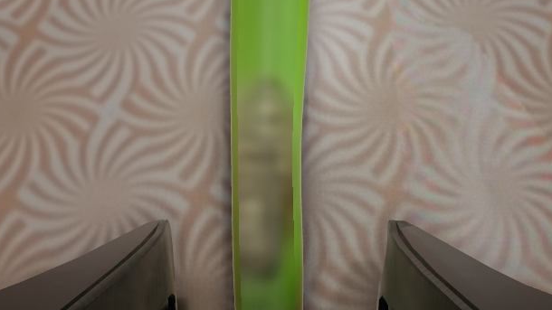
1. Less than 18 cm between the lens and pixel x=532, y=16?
yes
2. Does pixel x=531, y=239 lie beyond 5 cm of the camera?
yes
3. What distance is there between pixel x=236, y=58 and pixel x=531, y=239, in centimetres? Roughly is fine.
6 cm
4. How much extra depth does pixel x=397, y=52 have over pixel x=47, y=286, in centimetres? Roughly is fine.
6 cm
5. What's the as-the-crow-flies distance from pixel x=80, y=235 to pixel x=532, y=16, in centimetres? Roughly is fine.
9 cm
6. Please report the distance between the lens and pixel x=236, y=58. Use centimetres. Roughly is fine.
12 cm
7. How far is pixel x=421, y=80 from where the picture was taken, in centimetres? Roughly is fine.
13 cm
